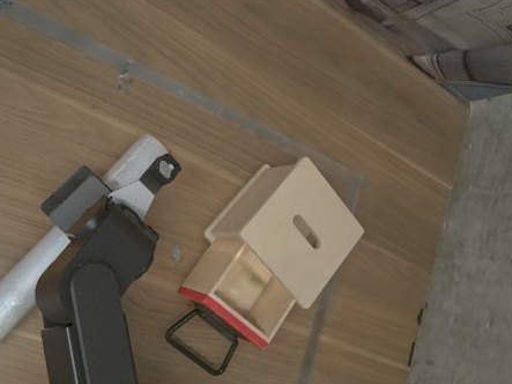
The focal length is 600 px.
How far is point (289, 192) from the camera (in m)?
0.80
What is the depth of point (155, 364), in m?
0.80
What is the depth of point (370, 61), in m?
1.05
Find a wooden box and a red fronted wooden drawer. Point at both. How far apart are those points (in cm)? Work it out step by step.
Wooden box: at (310, 211), depth ≈ 82.2 cm
Red fronted wooden drawer: at (220, 290), depth ≈ 85.2 cm
Difference in the image plane ≈ 17.0 cm
Depth difference = 85.2 - 82.2 = 3.0 cm
Total distance = √(difference in the image plane² + depth difference²) = √(17.0² + 3.0²) = 17.3 cm
